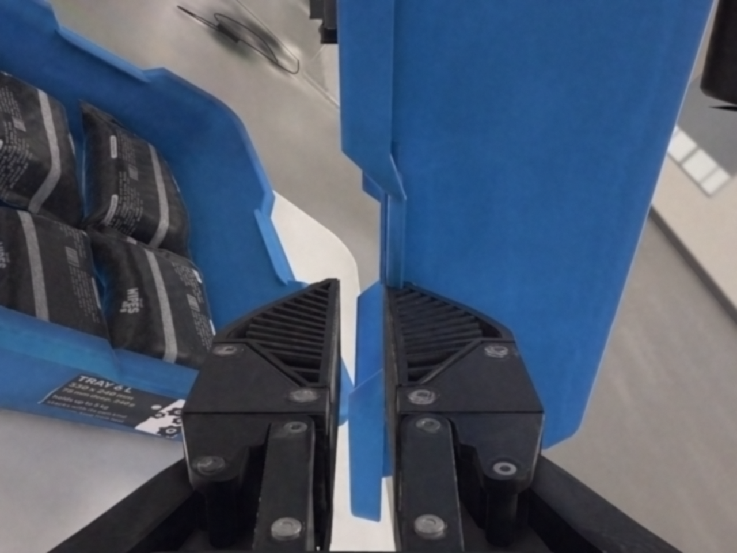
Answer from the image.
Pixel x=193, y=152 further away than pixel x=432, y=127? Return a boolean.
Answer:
true
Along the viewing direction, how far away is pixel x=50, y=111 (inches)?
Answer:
roughly 20.4 inches
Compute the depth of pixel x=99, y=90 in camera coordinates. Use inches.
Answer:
roughly 22.6 inches
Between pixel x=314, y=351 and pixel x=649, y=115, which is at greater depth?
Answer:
pixel x=649, y=115
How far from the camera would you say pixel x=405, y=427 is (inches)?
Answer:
roughly 4.7 inches
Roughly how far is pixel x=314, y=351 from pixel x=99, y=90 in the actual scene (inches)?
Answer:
roughly 19.2 inches
